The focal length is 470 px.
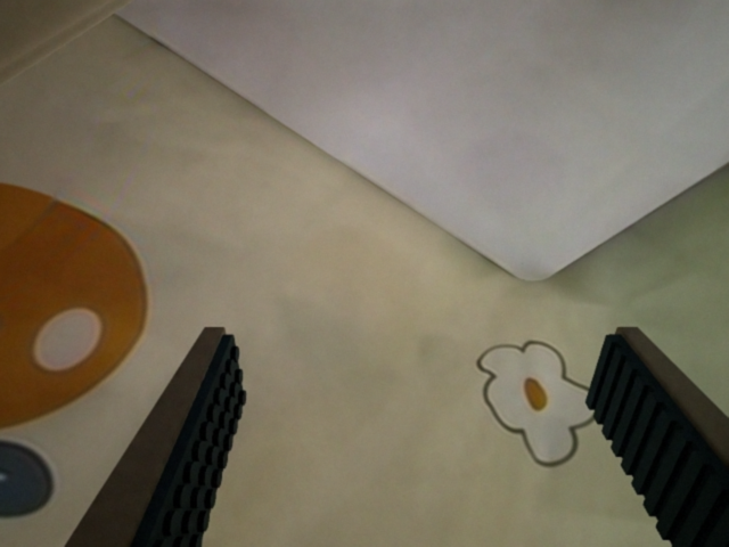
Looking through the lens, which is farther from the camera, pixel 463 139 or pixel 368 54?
pixel 463 139

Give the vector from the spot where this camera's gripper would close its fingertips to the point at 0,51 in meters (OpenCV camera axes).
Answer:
(-0.127, -0.084, 0.035)

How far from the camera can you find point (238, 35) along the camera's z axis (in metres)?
0.337

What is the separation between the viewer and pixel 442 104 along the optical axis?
331 mm

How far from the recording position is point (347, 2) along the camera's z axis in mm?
301

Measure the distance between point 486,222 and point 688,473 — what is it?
335mm

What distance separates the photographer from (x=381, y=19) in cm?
30.3

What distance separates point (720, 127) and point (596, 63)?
0.292 ft

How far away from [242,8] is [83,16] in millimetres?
161

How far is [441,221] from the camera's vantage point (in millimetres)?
407

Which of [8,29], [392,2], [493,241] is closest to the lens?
[8,29]

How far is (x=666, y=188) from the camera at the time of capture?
1.084 ft

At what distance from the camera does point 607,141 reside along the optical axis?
318 mm

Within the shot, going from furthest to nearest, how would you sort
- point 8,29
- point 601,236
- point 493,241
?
point 493,241 > point 601,236 > point 8,29

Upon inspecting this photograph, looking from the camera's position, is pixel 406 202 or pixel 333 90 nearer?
pixel 333 90

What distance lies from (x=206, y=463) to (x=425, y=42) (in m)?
0.297

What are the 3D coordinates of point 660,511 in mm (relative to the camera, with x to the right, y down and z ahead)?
(51, 41, 81)

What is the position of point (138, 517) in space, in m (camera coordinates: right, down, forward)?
(-0.029, 0.032, 0.061)

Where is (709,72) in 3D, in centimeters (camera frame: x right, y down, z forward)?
(20.1, -11.7, 27.4)

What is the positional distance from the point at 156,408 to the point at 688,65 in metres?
0.331

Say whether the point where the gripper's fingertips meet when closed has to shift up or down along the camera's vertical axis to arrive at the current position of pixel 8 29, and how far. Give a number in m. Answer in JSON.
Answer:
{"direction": "up", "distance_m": 0.090}

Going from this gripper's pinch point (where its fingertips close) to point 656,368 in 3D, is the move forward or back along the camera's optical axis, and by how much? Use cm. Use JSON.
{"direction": "back", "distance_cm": 2.7}

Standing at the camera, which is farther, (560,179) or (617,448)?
(560,179)

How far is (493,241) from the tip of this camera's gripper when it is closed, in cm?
31.3

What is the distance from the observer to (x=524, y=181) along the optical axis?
35.7cm

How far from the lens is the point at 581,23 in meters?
0.274

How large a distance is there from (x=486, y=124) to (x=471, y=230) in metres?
0.100
